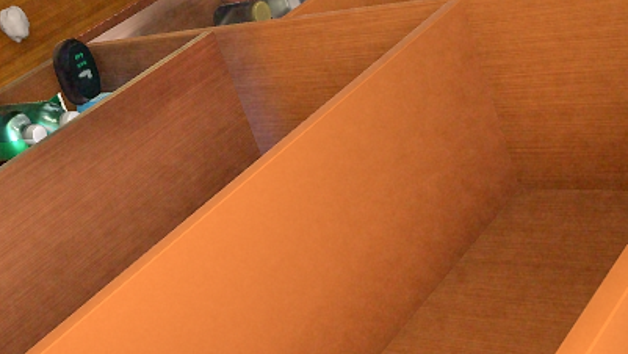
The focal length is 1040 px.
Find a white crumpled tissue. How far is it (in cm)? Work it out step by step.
Position in the image: (16, 28)
Edge pixels: (3, 9), (26, 37)
Apparent span = sqrt((26 - 3)^2 + (37 - 9)^2) = 36 px
True span: about 6.0 cm
Distance = focal length * true span / apparent span = 1040 * 6.0 / 36 = 173.3 cm
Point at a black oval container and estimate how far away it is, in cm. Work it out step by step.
Position in the image: (83, 75)
Edge pixels: (65, 39), (87, 103)
Apparent span = sqrt((87 - 65)^2 + (103 - 39)^2) = 68 px
True span: about 11.9 cm
Distance = focal length * true span / apparent span = 1040 * 11.9 / 68 = 182.0 cm
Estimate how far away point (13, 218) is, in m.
1.36
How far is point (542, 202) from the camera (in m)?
1.35
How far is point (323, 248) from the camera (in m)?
1.11
